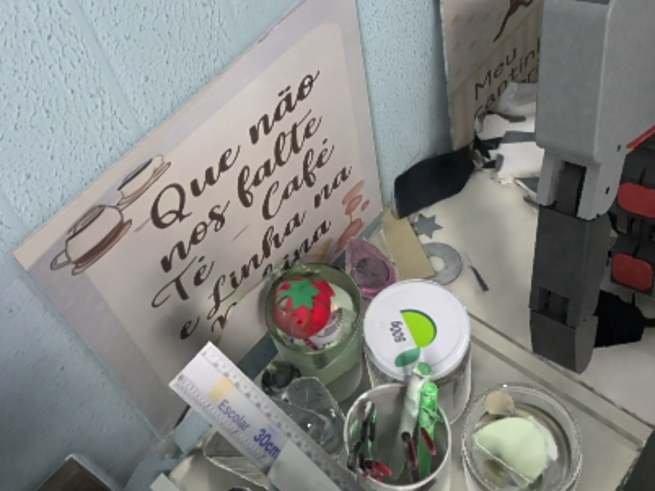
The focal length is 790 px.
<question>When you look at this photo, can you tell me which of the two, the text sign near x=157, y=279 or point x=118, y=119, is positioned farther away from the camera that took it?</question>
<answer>the text sign near x=157, y=279</answer>
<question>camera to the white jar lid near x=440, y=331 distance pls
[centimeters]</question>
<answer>62.1 centimetres</answer>
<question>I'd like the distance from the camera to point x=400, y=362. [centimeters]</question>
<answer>61.3 centimetres</answer>
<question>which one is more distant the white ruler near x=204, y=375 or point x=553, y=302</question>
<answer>point x=553, y=302</answer>
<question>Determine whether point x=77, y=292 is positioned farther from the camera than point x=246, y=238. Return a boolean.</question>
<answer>false</answer>
